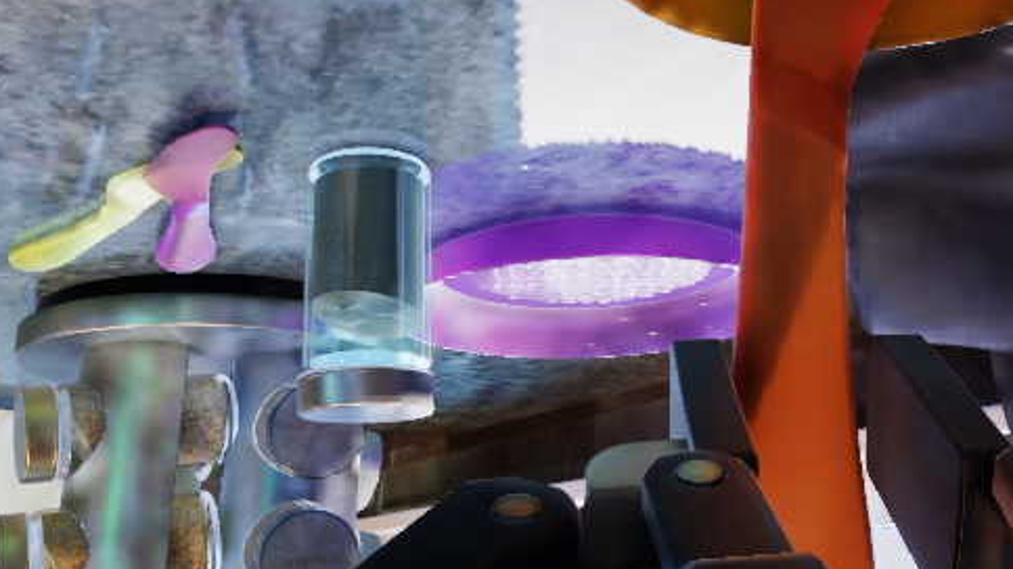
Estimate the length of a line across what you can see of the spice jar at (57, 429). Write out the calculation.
True size ≈ 4.1 cm
Edge pixels: (55, 387), (61, 478)
Apparent size = √((61 − 55)² + (478 − 387)²) = 91 px
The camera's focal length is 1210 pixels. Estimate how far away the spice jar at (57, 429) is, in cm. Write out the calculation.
Distance = focal length × true size / apparent size = 1210 × 4.1 / 91 = 54.5 cm
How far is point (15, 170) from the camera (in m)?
0.430
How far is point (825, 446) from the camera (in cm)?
16.3
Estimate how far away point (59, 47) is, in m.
0.344
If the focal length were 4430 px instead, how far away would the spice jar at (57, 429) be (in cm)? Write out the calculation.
Distance = focal length × true size / apparent size = 4430 × 4.1 / 91 = 199.6 cm
